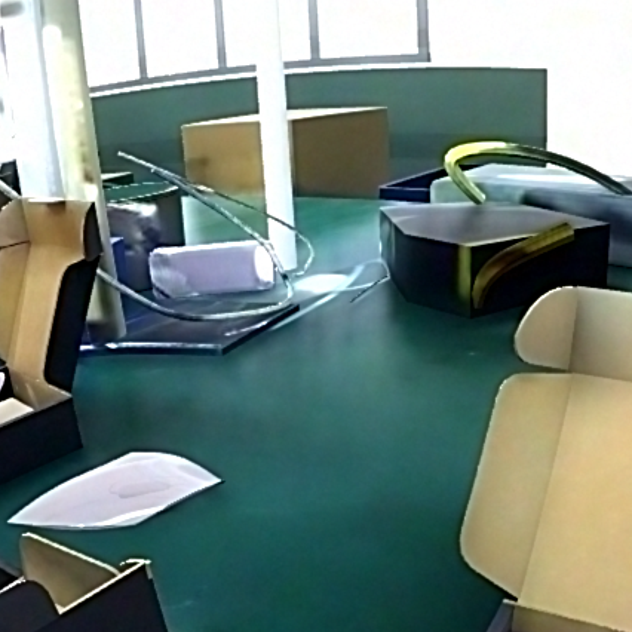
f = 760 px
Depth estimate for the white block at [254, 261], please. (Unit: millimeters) 749 millimetres.
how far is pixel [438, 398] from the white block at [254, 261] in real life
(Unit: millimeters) Best guess: 311 millimetres.
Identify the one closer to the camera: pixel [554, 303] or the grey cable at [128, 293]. Looks like pixel [554, 303].
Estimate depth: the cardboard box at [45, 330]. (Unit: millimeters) About 480 millimetres from the camera.
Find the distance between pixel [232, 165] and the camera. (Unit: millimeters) It's 1413 millimetres away.
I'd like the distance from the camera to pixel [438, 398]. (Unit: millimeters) It's 493 millimetres away.
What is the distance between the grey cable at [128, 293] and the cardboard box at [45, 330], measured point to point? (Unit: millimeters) My estimate is 102 millimetres.
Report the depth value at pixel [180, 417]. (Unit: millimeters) That's 490 millimetres.
